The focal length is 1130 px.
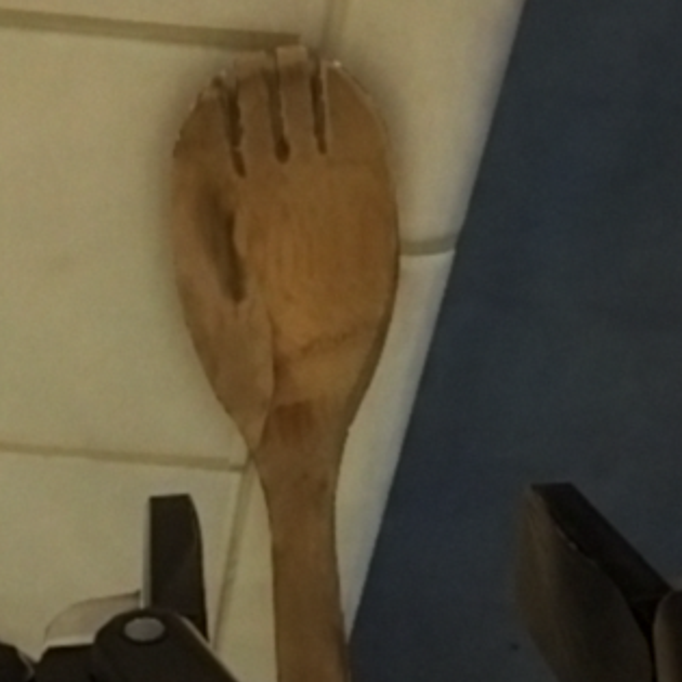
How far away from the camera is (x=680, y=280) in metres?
1.377

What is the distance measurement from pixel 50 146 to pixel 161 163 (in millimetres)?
26

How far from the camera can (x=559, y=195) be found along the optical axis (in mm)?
1305

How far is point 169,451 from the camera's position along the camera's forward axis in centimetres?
30.7

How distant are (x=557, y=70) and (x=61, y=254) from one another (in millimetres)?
1033

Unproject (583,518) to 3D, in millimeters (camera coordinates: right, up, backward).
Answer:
(32, -24, -156)

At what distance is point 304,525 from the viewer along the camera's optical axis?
0.321 m

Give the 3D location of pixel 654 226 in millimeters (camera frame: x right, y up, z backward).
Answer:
(334, 117, -1340)

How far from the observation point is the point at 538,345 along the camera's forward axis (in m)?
1.390

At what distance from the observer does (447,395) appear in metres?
1.404

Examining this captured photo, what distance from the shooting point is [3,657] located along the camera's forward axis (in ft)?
0.362

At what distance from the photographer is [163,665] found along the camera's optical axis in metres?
0.111

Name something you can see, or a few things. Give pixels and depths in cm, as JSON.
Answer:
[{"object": "wooden cooking fork", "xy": [267, 252], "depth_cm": 28.0}]

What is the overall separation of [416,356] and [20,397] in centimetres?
10.5
